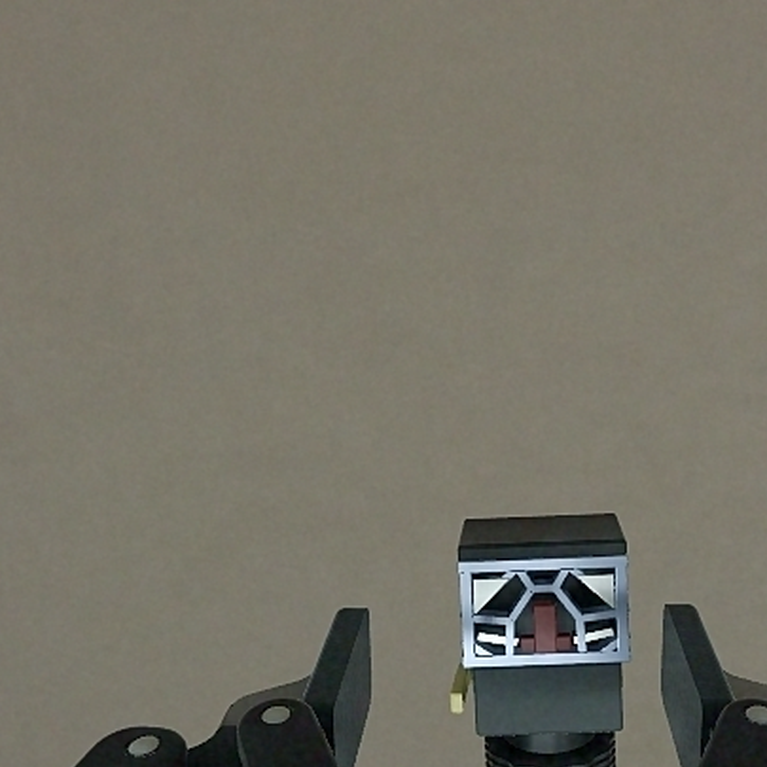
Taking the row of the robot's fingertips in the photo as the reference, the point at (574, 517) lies above it.
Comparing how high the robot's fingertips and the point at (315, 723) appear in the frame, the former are higher.
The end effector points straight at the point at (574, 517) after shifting 1.3 cm to the right and 1.9 cm up.
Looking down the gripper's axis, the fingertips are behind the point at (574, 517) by 1.7 cm.
